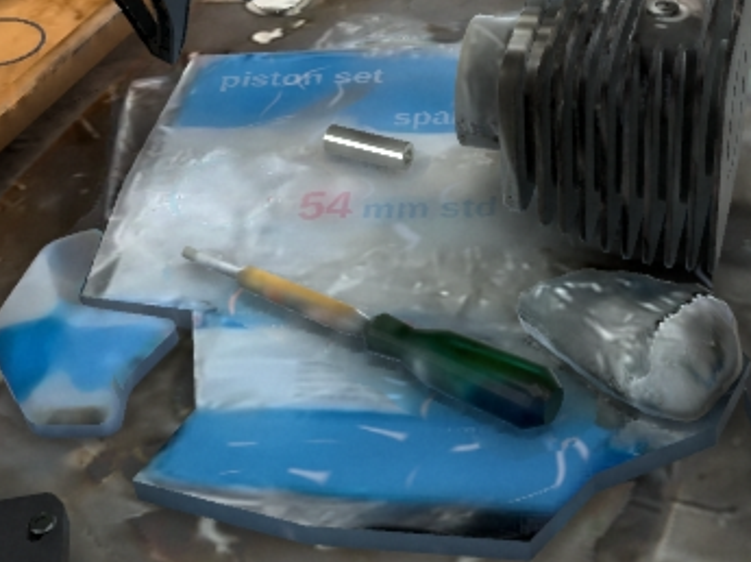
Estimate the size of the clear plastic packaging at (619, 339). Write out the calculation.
Physical size ~ 9.1 cm
Opposite edges: (520, 322), (741, 361)
Size in the image = sqrt((741 - 520)**2 + (361 - 322)**2) = 224 px
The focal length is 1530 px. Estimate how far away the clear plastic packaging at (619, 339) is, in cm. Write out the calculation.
Distance from the camera = focal length * physical size / size in the image = 1530 * 9.1 / 224 = 62.2 cm
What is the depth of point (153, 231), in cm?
70.6
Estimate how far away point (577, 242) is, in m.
0.687
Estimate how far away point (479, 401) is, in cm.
60.0
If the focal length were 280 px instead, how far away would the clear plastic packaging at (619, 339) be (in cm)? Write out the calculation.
Distance from the camera = focal length * physical size / size in the image = 280 * 9.1 / 224 = 11.4 cm
